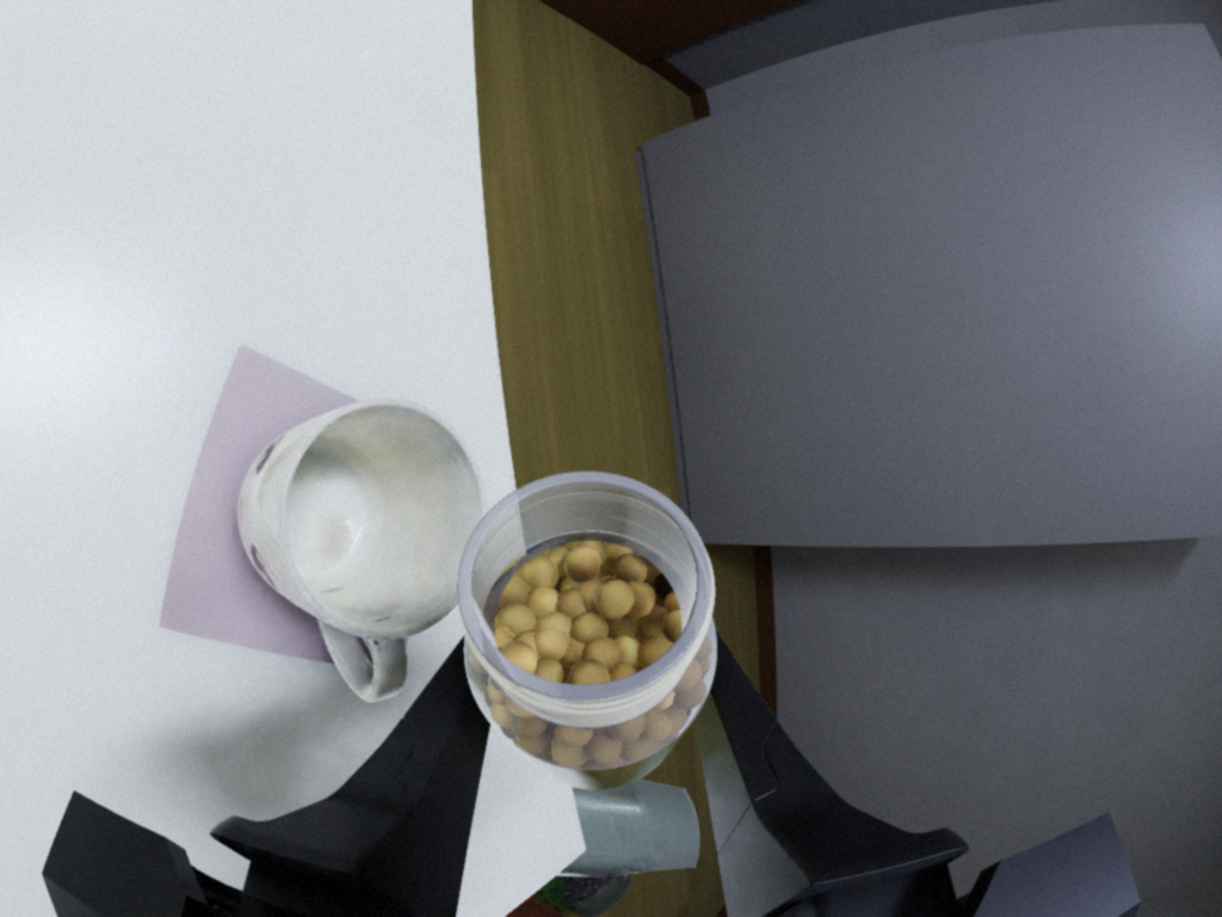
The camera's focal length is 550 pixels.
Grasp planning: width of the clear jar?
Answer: ~3.3 cm
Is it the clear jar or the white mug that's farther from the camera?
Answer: the white mug
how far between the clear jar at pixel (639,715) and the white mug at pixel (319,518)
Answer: ~18.6 cm
